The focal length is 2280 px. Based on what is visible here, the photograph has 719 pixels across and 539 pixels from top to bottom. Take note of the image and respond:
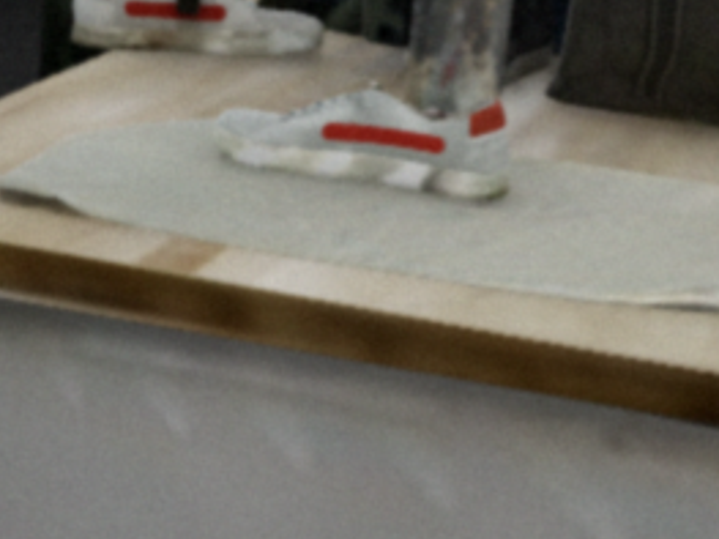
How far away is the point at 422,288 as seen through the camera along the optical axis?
153.9 cm

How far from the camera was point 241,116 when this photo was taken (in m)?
1.79

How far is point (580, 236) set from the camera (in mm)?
1681

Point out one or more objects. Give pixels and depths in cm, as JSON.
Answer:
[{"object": "white red sneaker", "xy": [222, 20], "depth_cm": 216.9}, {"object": "pale cloth", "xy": [99, 173], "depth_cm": 172.4}]

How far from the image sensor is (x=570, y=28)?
6.849 ft

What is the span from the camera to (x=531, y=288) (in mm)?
1552

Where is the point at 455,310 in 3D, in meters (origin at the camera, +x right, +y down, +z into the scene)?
(0.063, 0.027, 1.500)

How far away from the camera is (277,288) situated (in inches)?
59.46

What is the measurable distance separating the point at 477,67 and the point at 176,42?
1.246 ft

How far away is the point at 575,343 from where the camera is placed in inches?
57.33

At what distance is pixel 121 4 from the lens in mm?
2151

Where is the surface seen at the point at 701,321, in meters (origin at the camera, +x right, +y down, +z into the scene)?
(0.227, 0.034, 1.522)

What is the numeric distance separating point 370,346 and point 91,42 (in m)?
0.77
